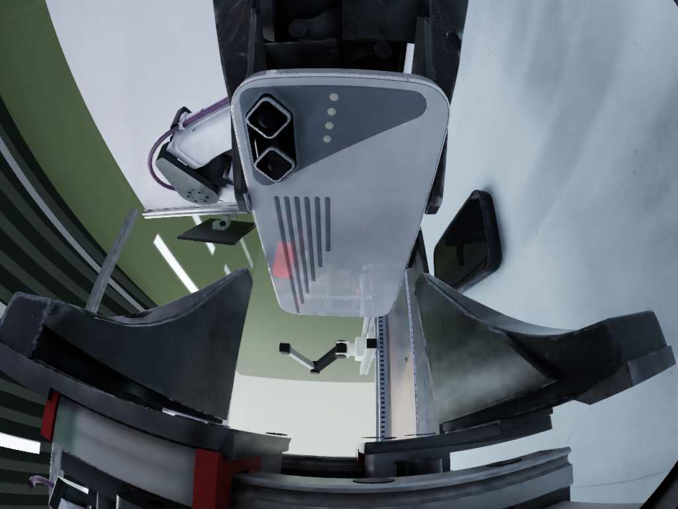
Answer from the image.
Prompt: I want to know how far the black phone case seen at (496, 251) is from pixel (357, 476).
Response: 18.7 cm

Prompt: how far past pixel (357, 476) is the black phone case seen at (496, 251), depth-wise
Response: 12.2 cm

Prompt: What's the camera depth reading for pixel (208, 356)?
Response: 9.7 cm

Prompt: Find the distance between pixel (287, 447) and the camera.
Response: 6.2 cm

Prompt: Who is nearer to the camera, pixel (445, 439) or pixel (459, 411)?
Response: pixel (445, 439)

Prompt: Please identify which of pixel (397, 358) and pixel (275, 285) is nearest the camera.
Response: pixel (275, 285)

